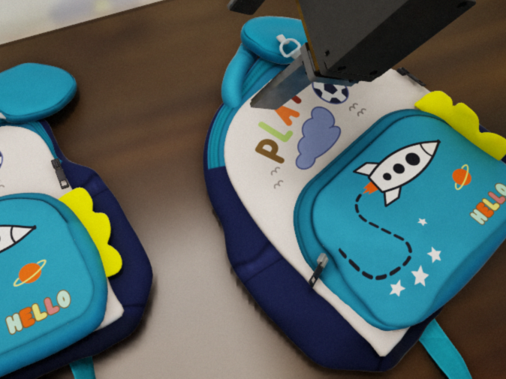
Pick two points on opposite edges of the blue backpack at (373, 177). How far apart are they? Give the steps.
Real size ~ 27.0 cm
Opposite edges: (272, 320), (437, 90)
Size in the image = sqrt((437 - 272)**2 + (320 - 90)**2) = 283 px
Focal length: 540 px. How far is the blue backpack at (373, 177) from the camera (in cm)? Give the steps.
Distance from the camera = focal length * real size / size in the image = 540 * 27.0 / 283 = 51.5 cm
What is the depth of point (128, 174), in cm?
56.6
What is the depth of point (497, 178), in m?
0.485
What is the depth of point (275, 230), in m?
0.488
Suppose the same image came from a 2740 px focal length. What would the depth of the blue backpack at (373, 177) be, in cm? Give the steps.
Distance from the camera = focal length * real size / size in the image = 2740 * 27.0 / 283 = 261.4 cm
